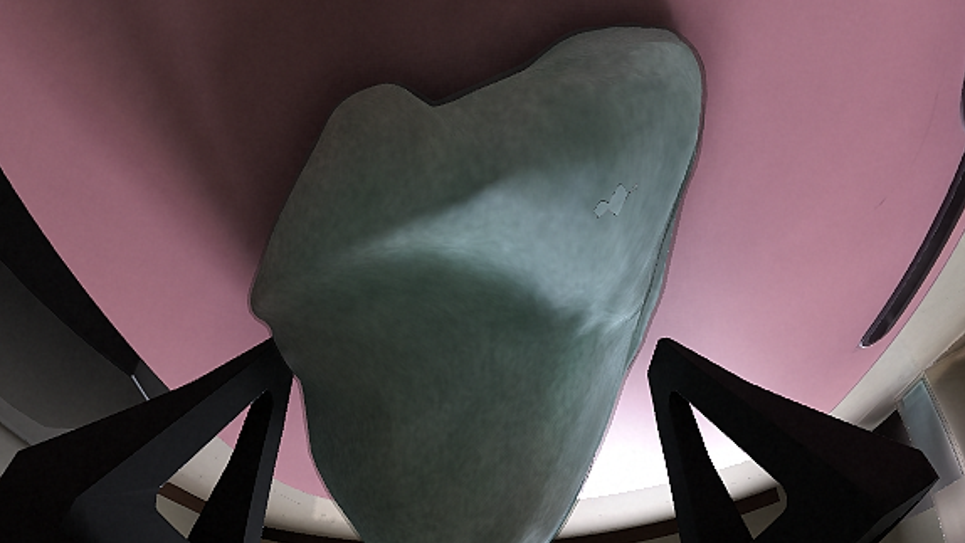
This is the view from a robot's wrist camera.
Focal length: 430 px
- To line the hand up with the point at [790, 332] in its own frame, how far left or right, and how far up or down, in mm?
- You'd move 124 millimeters to the right and 17 millimeters down.
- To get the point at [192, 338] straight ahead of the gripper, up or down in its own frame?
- Go down.
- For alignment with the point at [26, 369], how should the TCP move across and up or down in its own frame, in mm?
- To line the gripper up with the point at [26, 369] in its own frame, it should move 398 millimeters to the left and 142 millimeters down.
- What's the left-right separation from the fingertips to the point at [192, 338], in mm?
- Roughly 102 millimeters to the left.
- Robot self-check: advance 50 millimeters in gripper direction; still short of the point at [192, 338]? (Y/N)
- N.
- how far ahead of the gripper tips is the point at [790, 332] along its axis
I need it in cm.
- 2 centimeters in the pointing direction.
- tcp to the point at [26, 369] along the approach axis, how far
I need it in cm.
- Around 6 centimeters to go.
